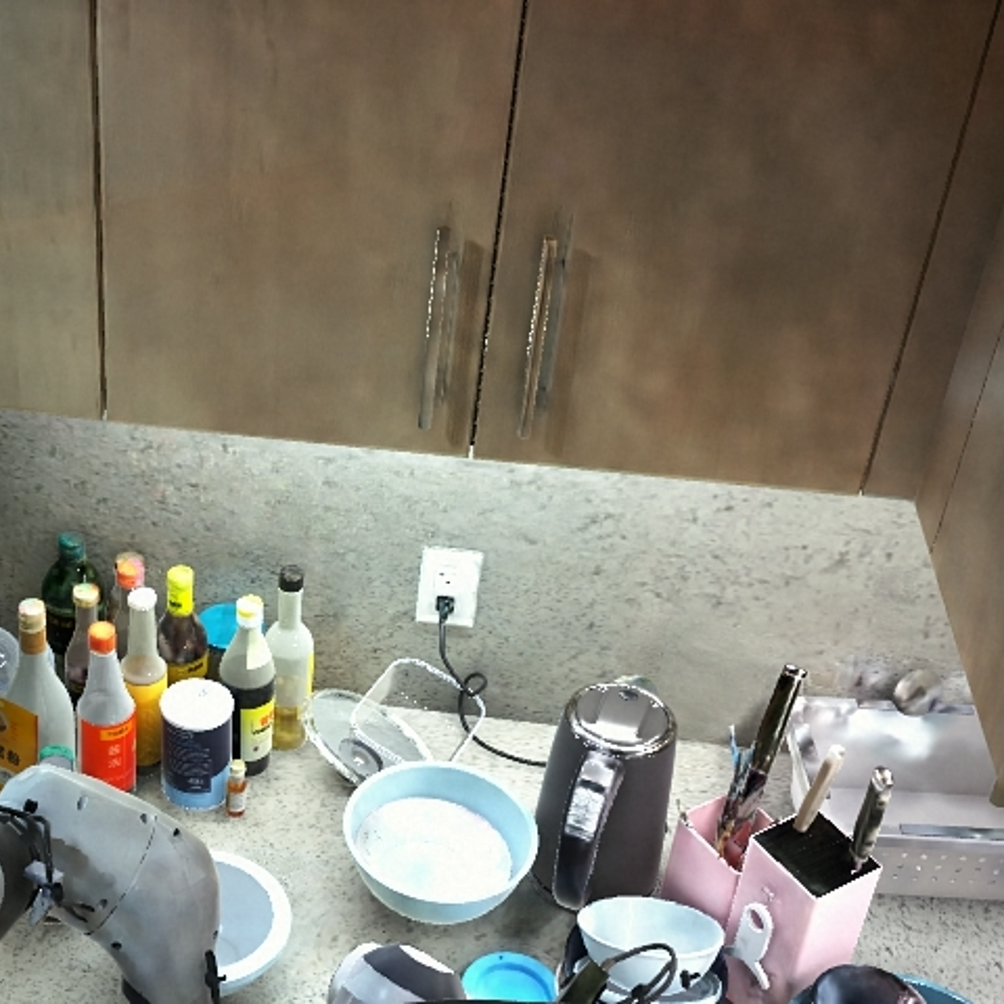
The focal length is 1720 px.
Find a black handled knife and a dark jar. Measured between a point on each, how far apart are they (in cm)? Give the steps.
Black handled knife: pixel (772, 733), depth ≈ 185.8 cm
Dark jar: pixel (193, 737), depth ≈ 201.3 cm
Gap in the image plane ≈ 63.2 cm
Depth gap = 201.3 - 185.8 = 15.5 cm
Straight-line distance = √(gap in the image plane² + depth gap²) = √(63.2² + 15.5²) = 65.1 cm
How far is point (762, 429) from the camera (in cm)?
161.5
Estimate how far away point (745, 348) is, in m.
1.569
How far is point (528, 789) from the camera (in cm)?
213.4
